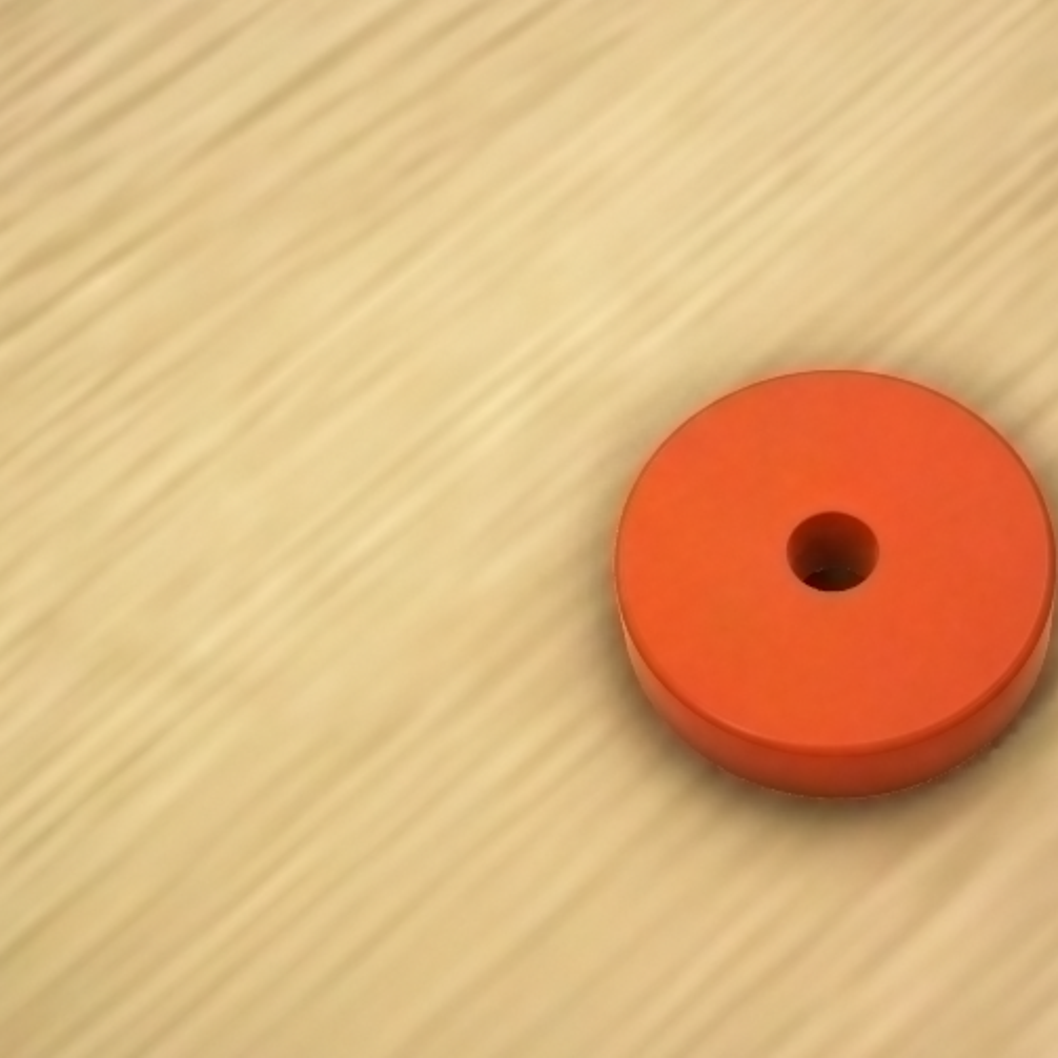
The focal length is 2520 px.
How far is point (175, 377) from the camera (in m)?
0.237
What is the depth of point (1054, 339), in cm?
22.6
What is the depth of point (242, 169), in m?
0.248
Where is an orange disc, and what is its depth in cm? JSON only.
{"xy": [812, 444], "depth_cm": 21.2}
